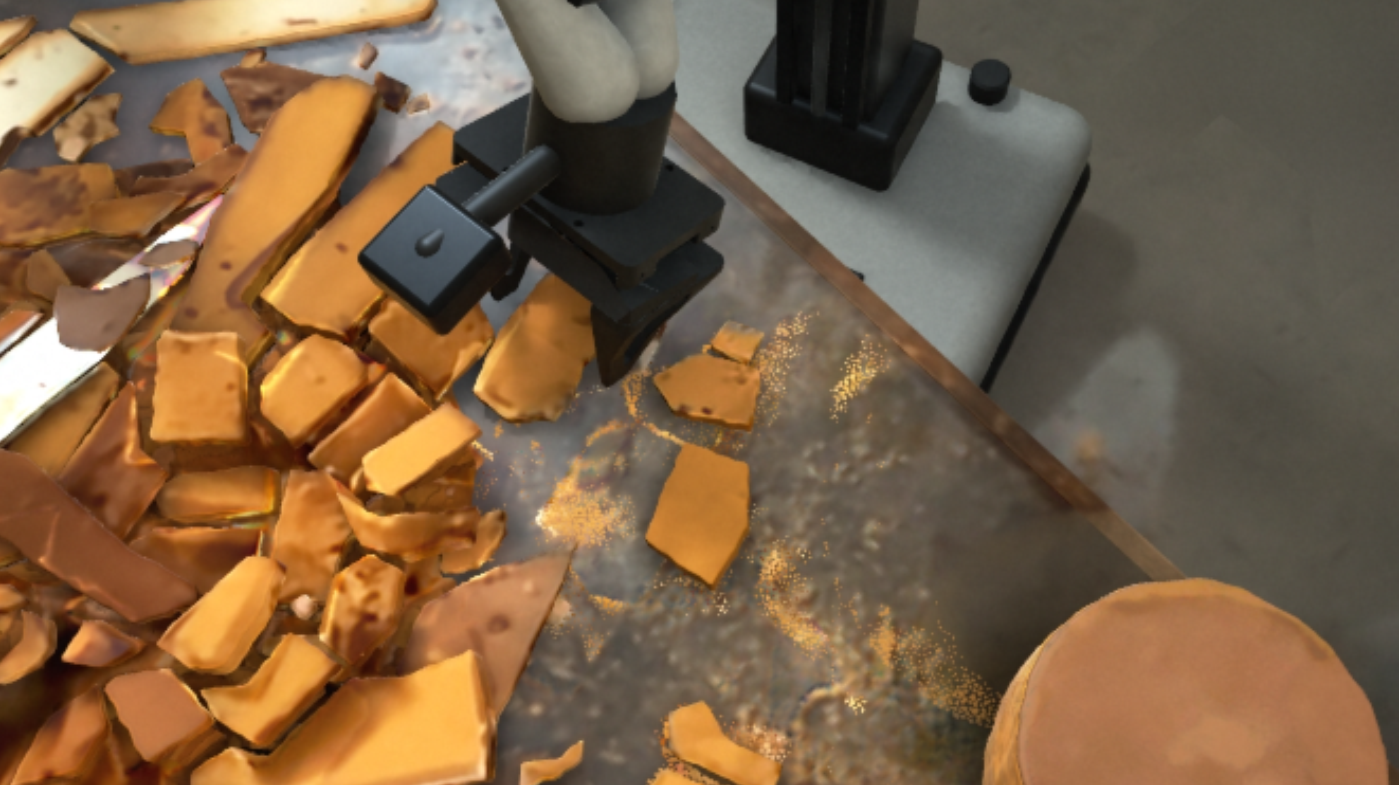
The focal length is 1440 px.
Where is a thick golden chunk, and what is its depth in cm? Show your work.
Pixel: (231, 606)
Edge pixels: (184, 666), (285, 565)
Apparent span = sqrt((285 - 184)^2 + (666 - 565)^2) = 143 px
Physical span ≈ 5.6 cm
Distance = focal length * physical span / apparent span = 1440 * 5.6 / 143 = 56.4 cm
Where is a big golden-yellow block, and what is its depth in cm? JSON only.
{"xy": [426, 716], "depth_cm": 59.2}
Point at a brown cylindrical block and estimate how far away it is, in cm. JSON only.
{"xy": [1211, 777], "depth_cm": 50.4}
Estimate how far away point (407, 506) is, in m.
0.632
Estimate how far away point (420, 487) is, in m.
0.633
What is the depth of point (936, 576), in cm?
62.4
